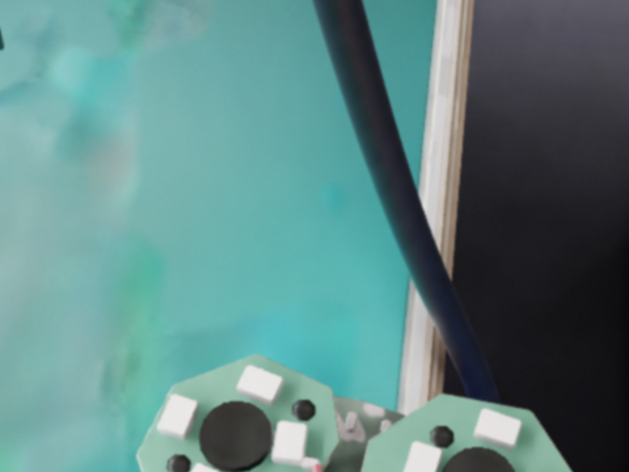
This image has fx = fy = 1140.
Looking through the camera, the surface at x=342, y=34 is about 137 mm away.
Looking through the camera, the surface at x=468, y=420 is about 117 mm away.
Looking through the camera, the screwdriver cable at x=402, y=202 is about 167 mm away.
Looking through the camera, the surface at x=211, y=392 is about 119 mm away.
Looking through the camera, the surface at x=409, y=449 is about 115 mm away.
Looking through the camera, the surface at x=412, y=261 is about 180 mm away.
